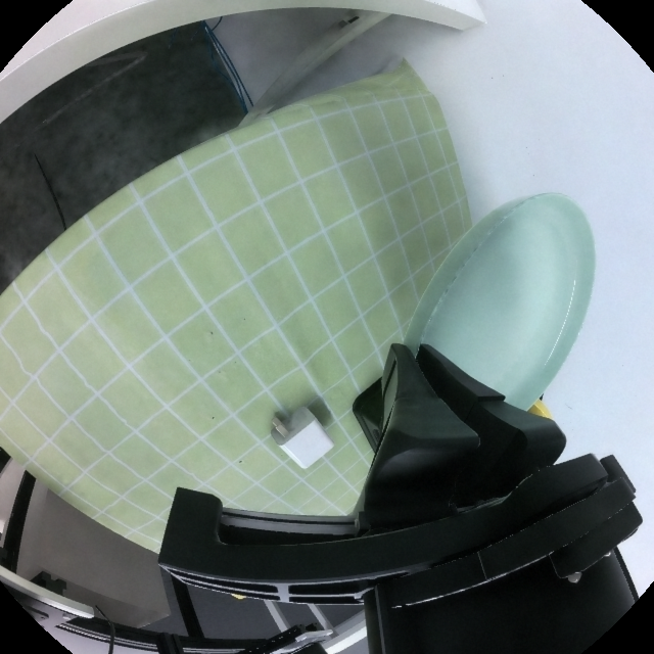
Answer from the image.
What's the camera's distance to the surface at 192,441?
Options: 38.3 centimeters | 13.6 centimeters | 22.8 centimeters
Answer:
22.8 centimeters
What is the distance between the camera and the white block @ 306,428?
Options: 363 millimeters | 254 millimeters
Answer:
254 millimeters
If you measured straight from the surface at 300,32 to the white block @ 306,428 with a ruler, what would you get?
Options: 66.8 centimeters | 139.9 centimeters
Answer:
66.8 centimeters
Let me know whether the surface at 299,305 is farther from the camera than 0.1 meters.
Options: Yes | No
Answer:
Yes
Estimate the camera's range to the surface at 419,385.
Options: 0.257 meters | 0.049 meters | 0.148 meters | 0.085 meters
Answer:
0.085 meters
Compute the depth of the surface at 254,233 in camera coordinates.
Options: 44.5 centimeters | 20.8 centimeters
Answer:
20.8 centimeters
